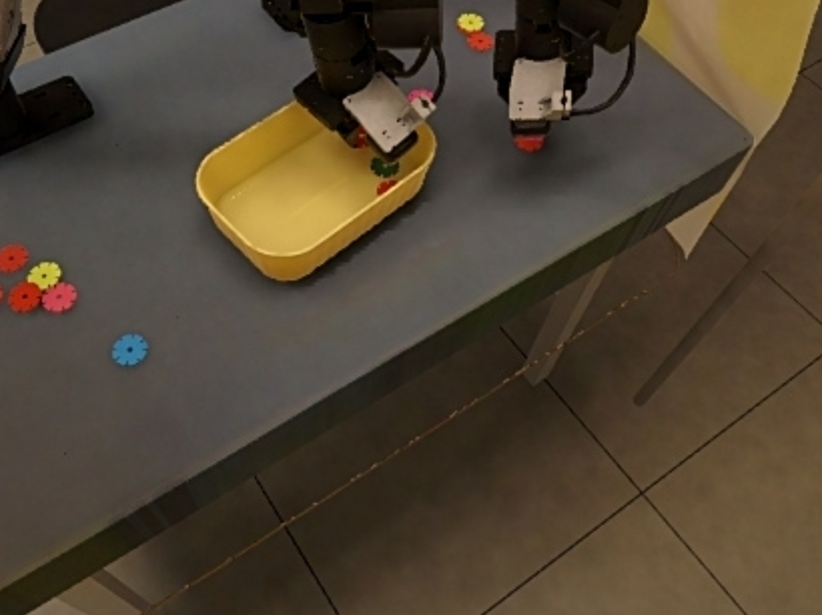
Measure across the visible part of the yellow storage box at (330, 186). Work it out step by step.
Actual span ≈ 16.5 cm
Edges: (277, 112), (364, 232)
Apparent span = √((364 − 277)² + (232 − 112)²) = 148 px
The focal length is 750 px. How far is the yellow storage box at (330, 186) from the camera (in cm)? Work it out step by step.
Depth = focal length × actual span / apparent span = 750 × 16.5 / 148 = 83.6 cm
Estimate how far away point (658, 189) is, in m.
0.863
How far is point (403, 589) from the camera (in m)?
1.335
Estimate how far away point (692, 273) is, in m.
1.708
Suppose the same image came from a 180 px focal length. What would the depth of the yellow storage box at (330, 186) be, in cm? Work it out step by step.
Depth = focal length × actual span / apparent span = 180 × 16.5 / 148 = 20.1 cm
